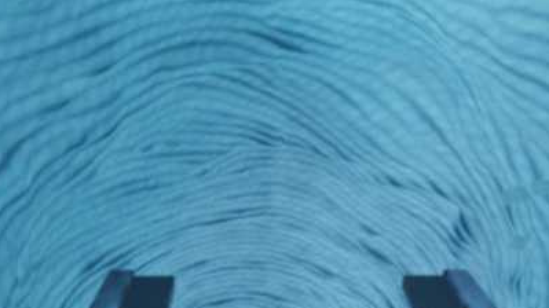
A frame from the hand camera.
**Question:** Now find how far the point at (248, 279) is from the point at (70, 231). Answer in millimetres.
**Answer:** 98

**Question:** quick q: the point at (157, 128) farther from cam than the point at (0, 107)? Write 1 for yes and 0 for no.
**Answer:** 1

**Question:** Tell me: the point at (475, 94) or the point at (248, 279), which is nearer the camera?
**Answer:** point at (475, 94)

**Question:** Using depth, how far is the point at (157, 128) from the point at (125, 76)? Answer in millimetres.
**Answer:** 21

